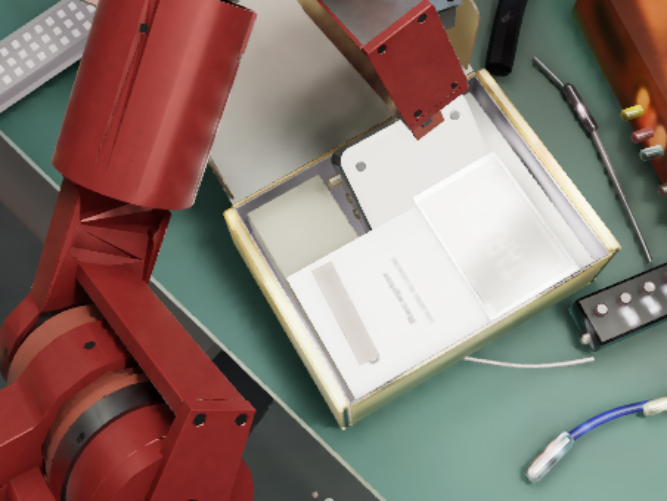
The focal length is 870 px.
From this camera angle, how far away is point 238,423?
12.38 inches

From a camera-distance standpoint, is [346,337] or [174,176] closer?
[174,176]

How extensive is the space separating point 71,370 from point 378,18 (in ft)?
0.773

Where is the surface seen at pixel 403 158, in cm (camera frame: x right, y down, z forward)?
(4.9, -6.4, 60.3)

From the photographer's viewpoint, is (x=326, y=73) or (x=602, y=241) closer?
(x=602, y=241)

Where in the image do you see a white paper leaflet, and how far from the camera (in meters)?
(382, 269), 0.599 meters

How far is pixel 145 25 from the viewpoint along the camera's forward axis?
13.52 inches

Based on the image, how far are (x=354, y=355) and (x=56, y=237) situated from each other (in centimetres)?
25.3

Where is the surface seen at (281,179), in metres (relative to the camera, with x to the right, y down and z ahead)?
(-0.037, -0.050, 0.610)

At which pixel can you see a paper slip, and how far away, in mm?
(368,352), 583 mm

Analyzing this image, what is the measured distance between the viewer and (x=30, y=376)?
35.5cm

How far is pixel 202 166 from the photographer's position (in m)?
0.386

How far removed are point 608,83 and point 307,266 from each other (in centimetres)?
29.0

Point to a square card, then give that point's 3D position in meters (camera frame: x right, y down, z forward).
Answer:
[500,234], at (0.115, -0.011, 0.601)

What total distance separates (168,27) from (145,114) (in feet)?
0.120

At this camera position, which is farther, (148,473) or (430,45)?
(430,45)

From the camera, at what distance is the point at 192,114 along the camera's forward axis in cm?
36.2

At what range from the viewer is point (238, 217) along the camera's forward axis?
60.3 centimetres

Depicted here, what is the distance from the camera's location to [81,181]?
36.2 cm

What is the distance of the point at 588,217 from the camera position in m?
0.591
